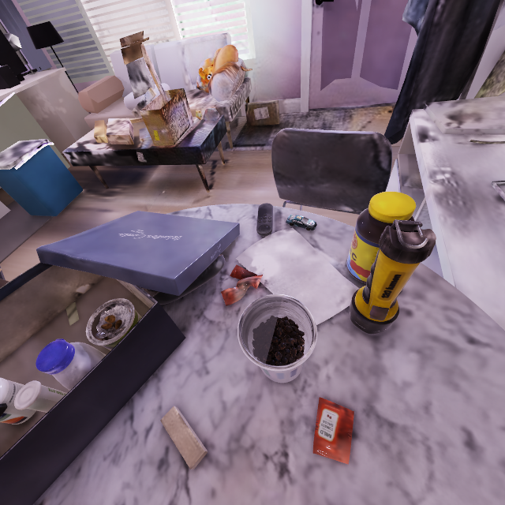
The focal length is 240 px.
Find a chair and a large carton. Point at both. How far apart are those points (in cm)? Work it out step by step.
Chair: pixel (310, 154), depth ~ 82.5 cm
Large carton: pixel (168, 122), depth ~ 168.3 cm
Offset in the image plane ~ 92.3 cm
Depth offset = 168.3 - 82.5 = 85.8 cm
Straight-line distance = sqrt(offset in the image plane**2 + depth offset**2) = sqrt(92.3**2 + 85.8**2) = 126.0 cm
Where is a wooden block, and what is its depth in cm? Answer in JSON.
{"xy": [182, 427], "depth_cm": 34.4}
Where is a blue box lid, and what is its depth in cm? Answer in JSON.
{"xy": [146, 263], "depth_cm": 40.5}
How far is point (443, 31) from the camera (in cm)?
94.3
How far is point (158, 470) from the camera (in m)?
0.330
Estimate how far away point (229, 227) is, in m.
0.556
